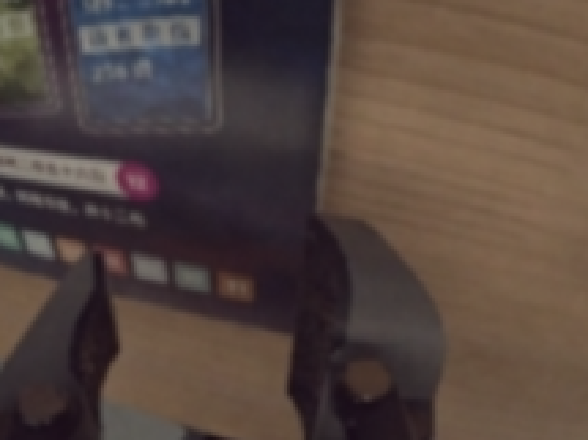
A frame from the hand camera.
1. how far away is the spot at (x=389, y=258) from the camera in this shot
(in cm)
9.5 centimetres.
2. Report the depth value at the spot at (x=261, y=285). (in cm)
17.2 centimetres.
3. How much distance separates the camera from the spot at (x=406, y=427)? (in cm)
7.5 centimetres.
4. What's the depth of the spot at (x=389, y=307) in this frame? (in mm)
88 millimetres.
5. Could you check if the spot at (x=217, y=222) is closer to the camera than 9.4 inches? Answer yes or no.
Yes.
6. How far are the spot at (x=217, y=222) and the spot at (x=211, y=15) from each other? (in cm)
6.2 centimetres.
